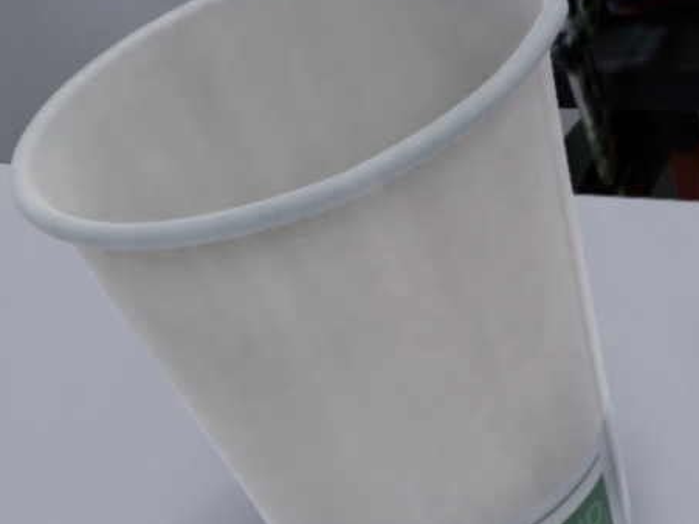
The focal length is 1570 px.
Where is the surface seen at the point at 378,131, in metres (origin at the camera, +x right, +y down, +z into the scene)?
(0.005, -0.024, 0.290)

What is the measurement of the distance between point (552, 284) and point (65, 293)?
0.225 metres

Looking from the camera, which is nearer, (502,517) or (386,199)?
(386,199)

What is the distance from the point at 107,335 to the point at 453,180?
210 millimetres

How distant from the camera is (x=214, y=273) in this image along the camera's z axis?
0.218m

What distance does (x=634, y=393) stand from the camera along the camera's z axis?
0.315m

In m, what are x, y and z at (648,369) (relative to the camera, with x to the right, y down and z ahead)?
(0.061, 0.022, 0.320)

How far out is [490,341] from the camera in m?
0.233

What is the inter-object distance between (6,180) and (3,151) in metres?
0.825

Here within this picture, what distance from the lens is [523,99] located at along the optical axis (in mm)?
223

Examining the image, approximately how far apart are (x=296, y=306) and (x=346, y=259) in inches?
0.41

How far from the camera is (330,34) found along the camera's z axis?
0.927 feet

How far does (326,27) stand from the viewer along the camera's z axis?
0.925 feet

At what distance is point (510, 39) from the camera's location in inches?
10.26

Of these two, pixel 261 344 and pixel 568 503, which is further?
pixel 568 503

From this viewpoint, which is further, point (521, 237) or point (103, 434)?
point (103, 434)

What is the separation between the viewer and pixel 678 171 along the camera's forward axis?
68.8cm
